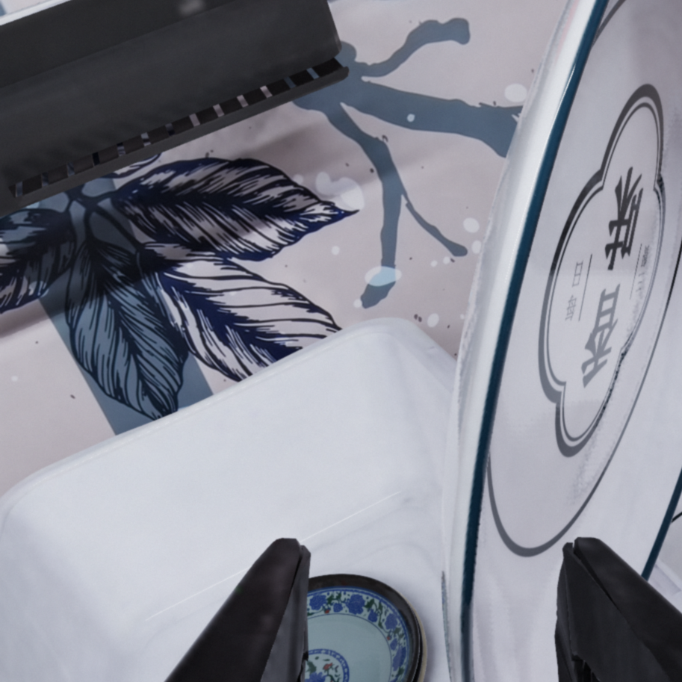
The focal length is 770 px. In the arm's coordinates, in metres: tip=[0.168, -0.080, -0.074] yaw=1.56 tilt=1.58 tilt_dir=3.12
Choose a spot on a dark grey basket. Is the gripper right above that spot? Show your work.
Dark grey basket: at (86, 101)
Going straight down, the gripper lands at: (443, 616)
Error right in the image: about -0.147 m
Error up in the image: about 0.326 m
Image right, in the arm's axes = (cos(yaw), sin(yaw)) = (cos(1.56), sin(1.56)) = (0.011, 1.000)
Image up, in the arm's axes = (-sin(yaw), cos(yaw)) = (-1.000, 0.011)
Move = error right * image right + error up * image up = -0.147 * (0.011, 1.000) + 0.326 * (-1.000, 0.011) = (-0.328, -0.143) m
Goal = tip + move = (0.168, -0.080) + (-0.328, -0.143) = (-0.160, -0.223) m
Distance to move = sqrt((-0.328)^2 + (-0.143)^2) = 0.358 m
Lined up (within 0.02 m)? 0.358 >= 0.02, so no
